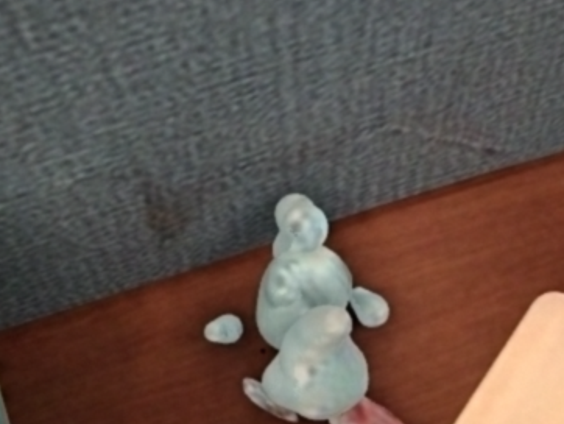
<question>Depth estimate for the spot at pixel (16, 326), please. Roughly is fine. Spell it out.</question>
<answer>thirty-nine centimetres</answer>
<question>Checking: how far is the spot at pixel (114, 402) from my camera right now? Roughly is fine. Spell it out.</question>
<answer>thirty-seven centimetres</answer>
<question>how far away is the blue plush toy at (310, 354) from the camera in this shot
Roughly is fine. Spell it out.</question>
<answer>thirty-three centimetres</answer>
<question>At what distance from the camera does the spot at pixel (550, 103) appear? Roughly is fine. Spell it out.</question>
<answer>thirty-nine centimetres</answer>
